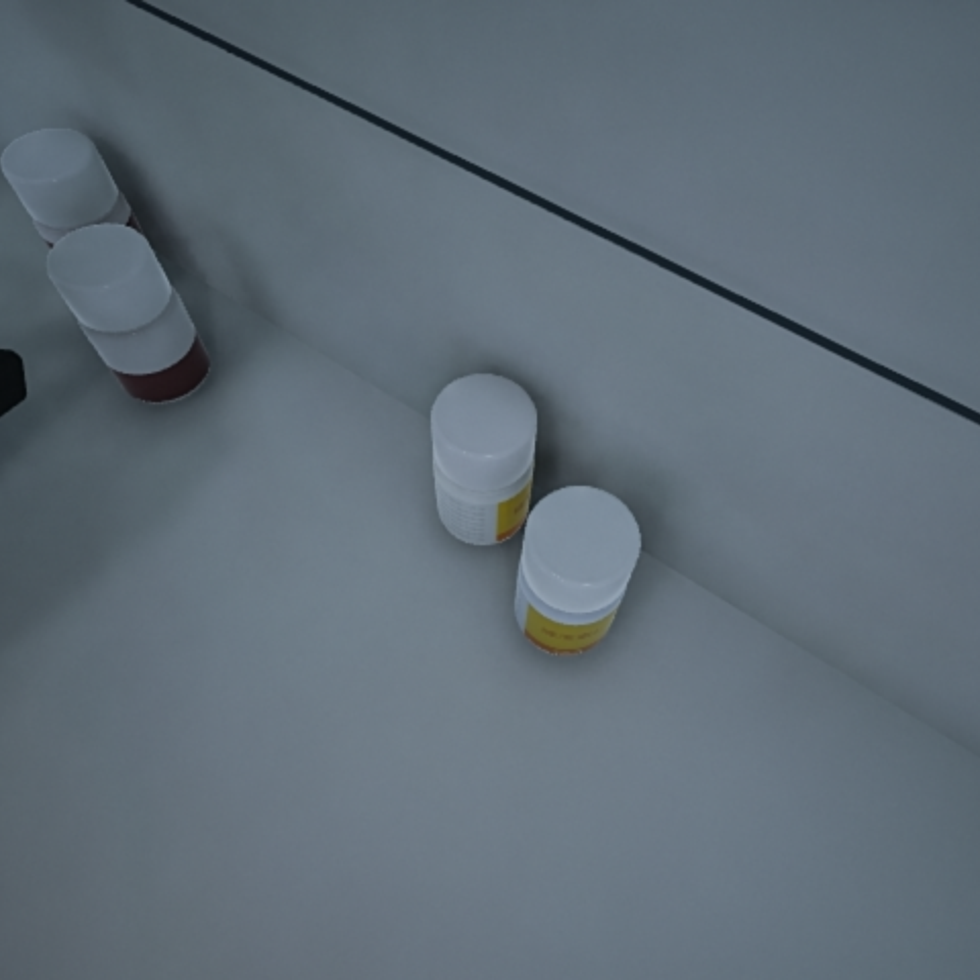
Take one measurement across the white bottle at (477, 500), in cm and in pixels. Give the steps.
Real span ~ 2.8 cm
Edge pixels: (437, 499), (528, 503)
Apparent span = sqrt((528 - 437)**2 + (503 - 499)**2) = 91 px
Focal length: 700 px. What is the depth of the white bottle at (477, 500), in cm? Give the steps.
Distance = focal length * real span / apparent span = 700 * 2.8 / 91 = 21.5 cm
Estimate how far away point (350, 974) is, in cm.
17.1
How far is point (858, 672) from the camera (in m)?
0.210
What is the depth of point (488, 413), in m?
0.191
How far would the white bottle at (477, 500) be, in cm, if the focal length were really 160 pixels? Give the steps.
Distance = focal length * real span / apparent span = 160 * 2.8 / 91 = 4.9 cm
